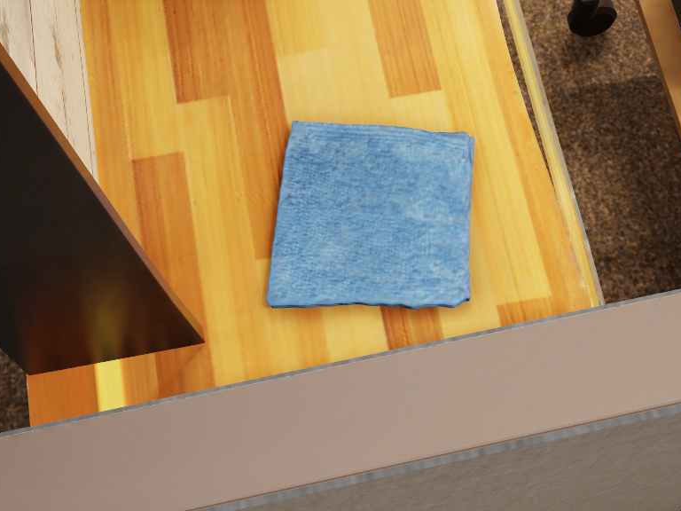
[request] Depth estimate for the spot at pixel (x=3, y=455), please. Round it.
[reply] 31 centimetres
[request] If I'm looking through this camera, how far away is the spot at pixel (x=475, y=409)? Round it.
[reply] 31 centimetres
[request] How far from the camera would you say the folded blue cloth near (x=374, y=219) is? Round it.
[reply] 60 centimetres
